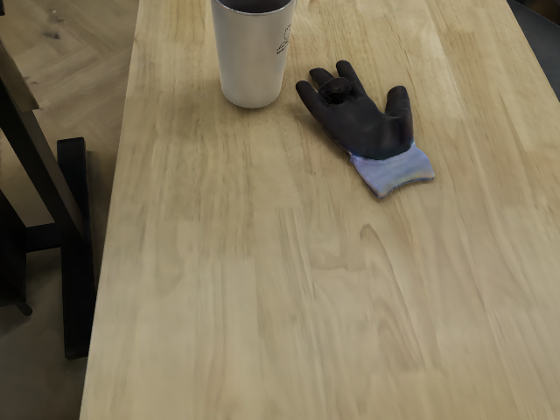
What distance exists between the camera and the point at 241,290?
0.445 metres

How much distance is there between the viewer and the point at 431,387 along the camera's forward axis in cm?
40.9

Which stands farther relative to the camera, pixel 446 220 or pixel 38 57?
pixel 38 57

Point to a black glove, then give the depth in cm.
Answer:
(390, 159), 52.6 cm

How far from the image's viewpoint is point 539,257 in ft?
1.589

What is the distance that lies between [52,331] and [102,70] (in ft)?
2.737

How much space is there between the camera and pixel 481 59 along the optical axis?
2.109ft

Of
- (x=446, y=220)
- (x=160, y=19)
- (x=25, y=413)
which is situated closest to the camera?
(x=446, y=220)

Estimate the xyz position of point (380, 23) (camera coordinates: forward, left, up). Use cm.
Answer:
(67.2, -13.4, 24.9)

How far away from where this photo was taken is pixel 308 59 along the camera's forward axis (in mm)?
623

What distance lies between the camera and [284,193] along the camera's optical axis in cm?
50.7

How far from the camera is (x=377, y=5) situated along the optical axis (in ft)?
2.274

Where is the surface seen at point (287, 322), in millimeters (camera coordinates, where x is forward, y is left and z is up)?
(432, -6, -96)

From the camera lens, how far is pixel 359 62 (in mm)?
625

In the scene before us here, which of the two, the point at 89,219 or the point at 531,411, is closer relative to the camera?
the point at 531,411

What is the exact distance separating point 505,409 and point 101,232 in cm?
104.7

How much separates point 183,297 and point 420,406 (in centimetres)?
21.5

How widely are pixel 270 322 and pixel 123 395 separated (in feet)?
0.425
